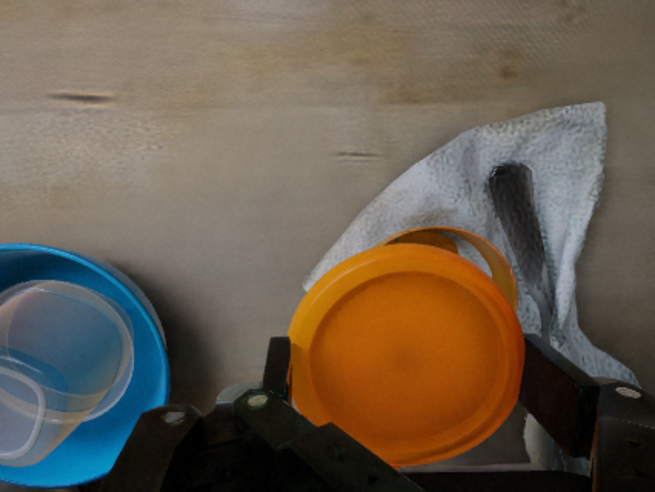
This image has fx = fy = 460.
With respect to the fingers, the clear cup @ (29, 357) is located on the left.
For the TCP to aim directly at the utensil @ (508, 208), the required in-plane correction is 68 mm right and 41 mm up.
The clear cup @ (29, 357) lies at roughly 173 mm from the camera.
